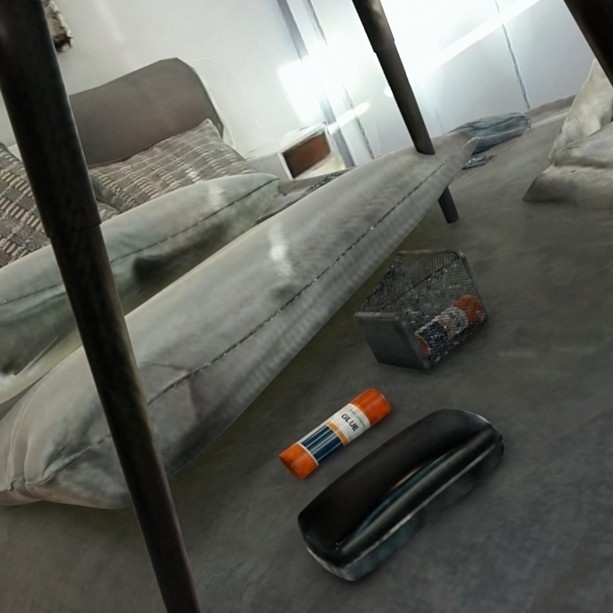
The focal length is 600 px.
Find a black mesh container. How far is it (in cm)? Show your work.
Pixel: (392, 329)
Edge pixels: (369, 347), (469, 265)
Apparent span = √((469 − 369)² + (347 − 265)²) = 129 px
Actual span ≈ 13.3 cm
Depth = focal length × actual span / apparent span = 600 × 13.3 / 129 = 61.9 cm
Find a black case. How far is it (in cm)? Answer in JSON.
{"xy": [360, 533], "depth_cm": 39.1}
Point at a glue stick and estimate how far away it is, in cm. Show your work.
Pixel: (343, 425)
Edge pixels: (287, 469), (361, 412)
Apparent span = √((361 − 287)² + (469 − 412)²) = 93 px
Actual span ≈ 8.4 cm
Depth = focal length × actual span / apparent span = 600 × 8.4 / 93 = 54.2 cm
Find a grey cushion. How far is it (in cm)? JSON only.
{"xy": [234, 319], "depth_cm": 59.8}
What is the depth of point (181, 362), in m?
0.55
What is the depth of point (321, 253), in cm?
69.0
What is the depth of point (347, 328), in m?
0.77
